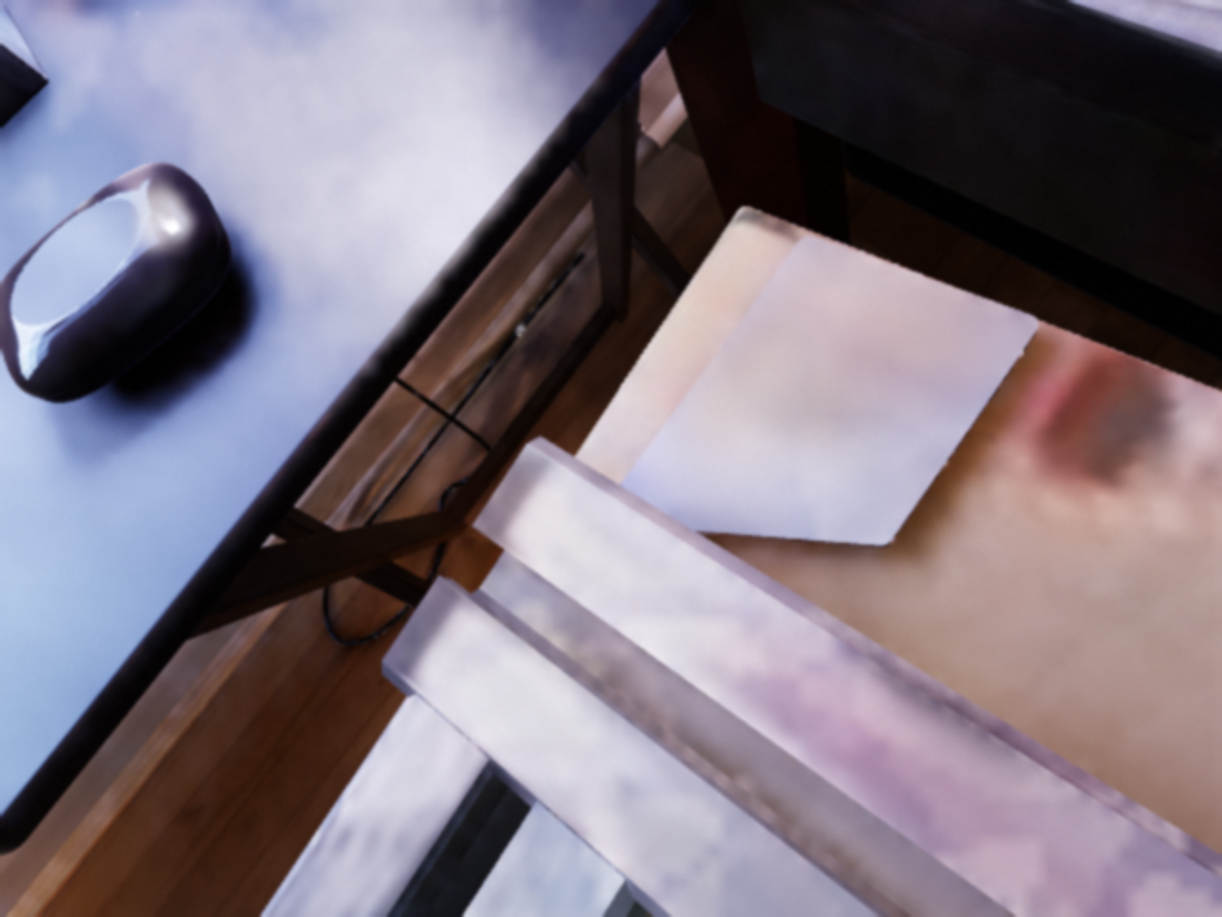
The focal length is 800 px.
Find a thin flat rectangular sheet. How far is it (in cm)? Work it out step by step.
Location: (839, 455)
Opposite edges: (740, 536), (923, 275)
Apparent size = √((923 − 740)² + (536 − 275)²) = 319 px
Actual size ≈ 5.8 cm
Distance = focal length × actual size / apparent size = 800 × 5.8 / 319 = 14.5 cm
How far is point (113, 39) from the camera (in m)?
0.36
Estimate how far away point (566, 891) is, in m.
0.09
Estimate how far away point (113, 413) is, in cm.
29.2
